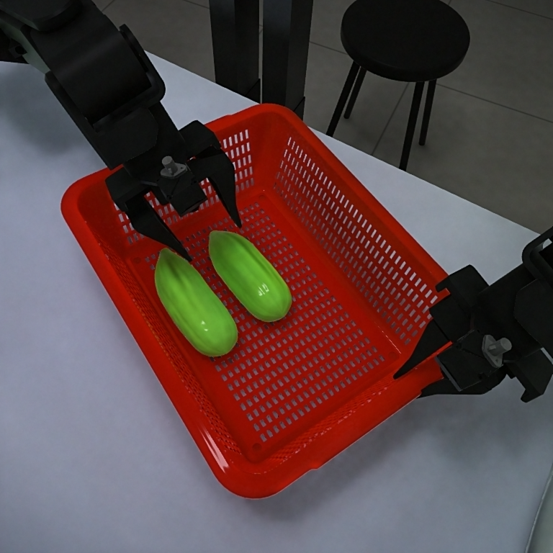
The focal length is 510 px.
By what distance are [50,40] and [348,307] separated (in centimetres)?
37.2

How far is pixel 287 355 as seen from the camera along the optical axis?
53.1 centimetres

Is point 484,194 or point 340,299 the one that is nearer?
point 340,299

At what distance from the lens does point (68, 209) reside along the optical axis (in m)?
0.485

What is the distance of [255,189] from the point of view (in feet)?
2.084

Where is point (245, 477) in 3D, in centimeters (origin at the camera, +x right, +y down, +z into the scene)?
(-2.2, 14.6, 37.4)

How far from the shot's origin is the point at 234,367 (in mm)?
523

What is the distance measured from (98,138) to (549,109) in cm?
185.9

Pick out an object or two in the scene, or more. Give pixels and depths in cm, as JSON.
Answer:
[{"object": "green elongated vegetable", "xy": [214, 340], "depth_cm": 49.1}, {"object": "stool", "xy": [420, 29], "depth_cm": 126.5}, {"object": "red plastic basket", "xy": [353, 412], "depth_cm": 40.3}]

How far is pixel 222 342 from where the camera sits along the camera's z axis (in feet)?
1.620

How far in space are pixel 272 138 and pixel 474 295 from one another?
0.309 m

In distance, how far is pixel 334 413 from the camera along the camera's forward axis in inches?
19.04

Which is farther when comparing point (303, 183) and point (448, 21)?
point (448, 21)

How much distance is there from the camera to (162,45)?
190.8cm

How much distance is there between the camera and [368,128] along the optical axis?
1733 millimetres

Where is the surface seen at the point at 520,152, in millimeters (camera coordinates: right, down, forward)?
(811, -414, 1705)

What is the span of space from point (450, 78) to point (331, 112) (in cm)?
48.7

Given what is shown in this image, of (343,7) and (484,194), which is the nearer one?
(484,194)
